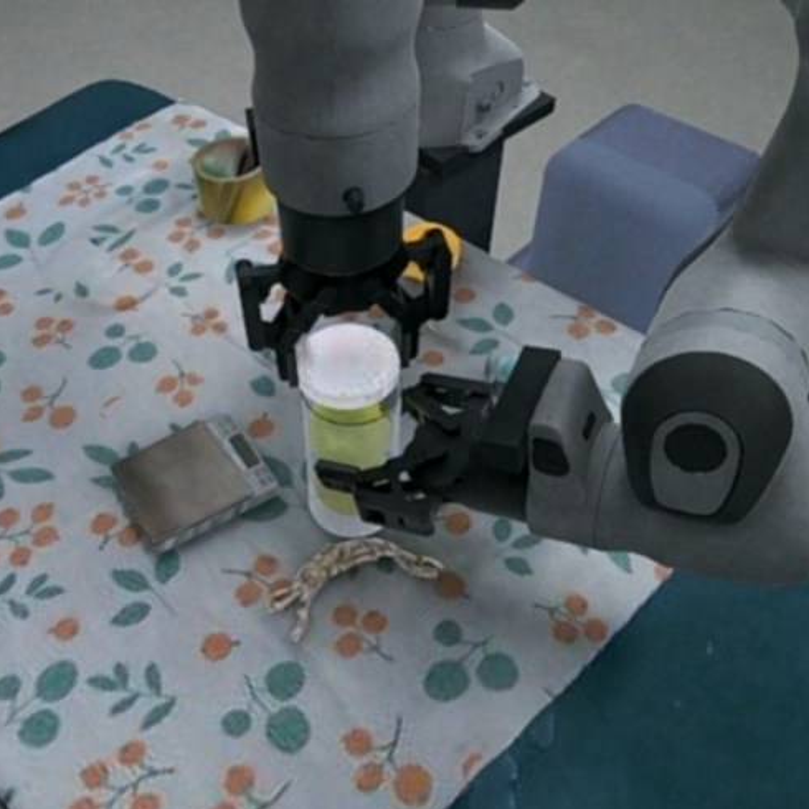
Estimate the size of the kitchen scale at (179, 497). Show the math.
Physical span ≈ 12.4 cm
Edges: (132, 510), (254, 449)
Span in pixels = sqrt((254 - 132)^2 + (510 - 449)^2) = 136 px
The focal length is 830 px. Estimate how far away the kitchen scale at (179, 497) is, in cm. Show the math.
Distance = focal length * physical span / span in pixels = 830 * 12.4 / 136 = 75.7 cm
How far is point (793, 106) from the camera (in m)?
0.432
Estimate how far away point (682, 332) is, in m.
0.463
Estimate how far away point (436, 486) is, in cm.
59.1
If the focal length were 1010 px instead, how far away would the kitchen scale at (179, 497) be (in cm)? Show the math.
Distance = focal length * physical span / span in pixels = 1010 * 12.4 / 136 = 92.1 cm
